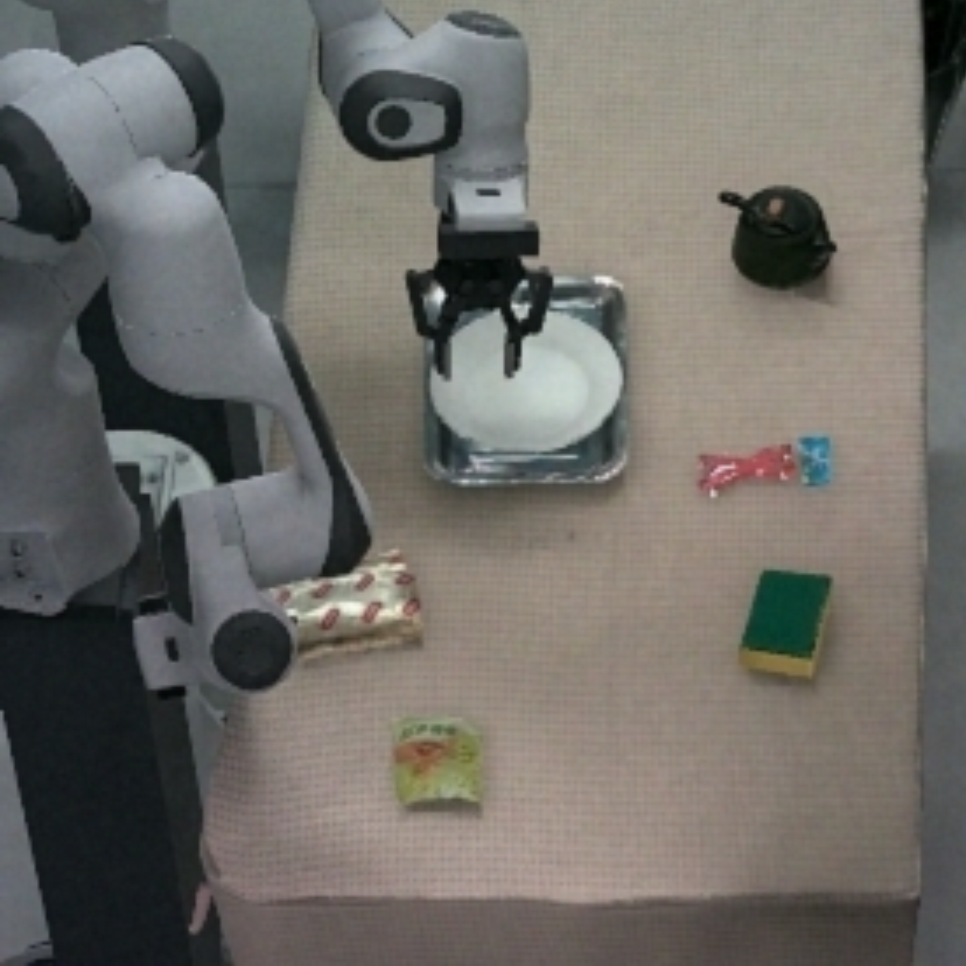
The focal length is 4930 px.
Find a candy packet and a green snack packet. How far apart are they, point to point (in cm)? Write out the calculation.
Candy packet: at (806, 460), depth ≈ 465.4 cm
Green snack packet: at (421, 743), depth ≈ 441.4 cm
Offset in the image plane ≈ 42.5 cm
Depth offset = 465.4 - 441.4 = 24.0 cm
Total distance = sqrt(offset in the image plane^2 + depth offset^2) = sqrt(42.5^2 + 24.0^2) = 48.8 cm
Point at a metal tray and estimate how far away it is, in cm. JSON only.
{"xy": [596, 299], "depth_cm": 478.2}
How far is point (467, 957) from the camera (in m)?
4.405
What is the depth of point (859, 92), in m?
4.978
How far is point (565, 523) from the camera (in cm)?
460.6
